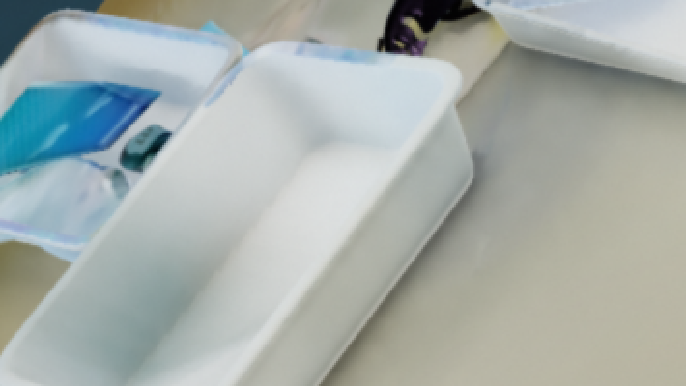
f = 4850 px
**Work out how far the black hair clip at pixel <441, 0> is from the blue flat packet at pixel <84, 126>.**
That's roughly 1.0 ft.

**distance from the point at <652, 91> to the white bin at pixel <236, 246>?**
It's about 1.1 ft.

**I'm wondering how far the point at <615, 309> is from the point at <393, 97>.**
About 1.0 ft.

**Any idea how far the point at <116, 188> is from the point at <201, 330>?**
About 0.6 ft apart.

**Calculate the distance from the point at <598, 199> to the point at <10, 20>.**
It's about 7.4 ft.

